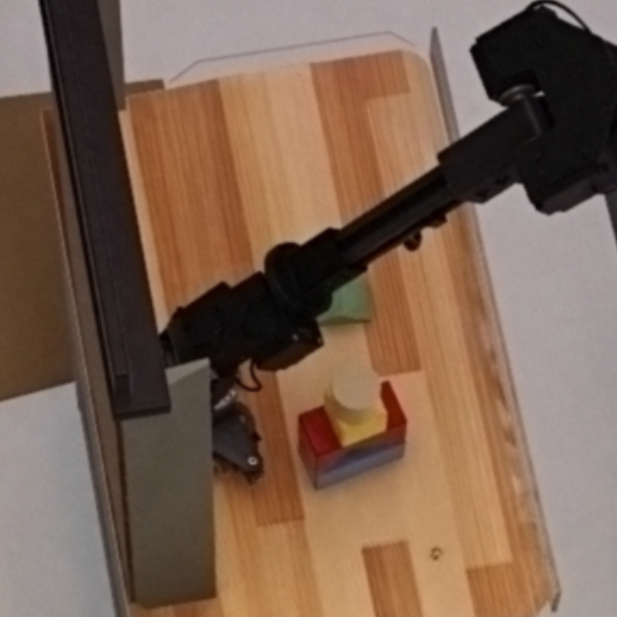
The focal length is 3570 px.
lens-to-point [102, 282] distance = 181 cm.
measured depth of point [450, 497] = 219 cm.
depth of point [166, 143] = 228 cm.
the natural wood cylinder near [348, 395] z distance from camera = 209 cm.
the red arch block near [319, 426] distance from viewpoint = 214 cm.
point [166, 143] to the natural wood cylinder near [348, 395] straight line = 27 cm.
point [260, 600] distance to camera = 216 cm.
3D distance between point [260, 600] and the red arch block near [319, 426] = 11 cm.
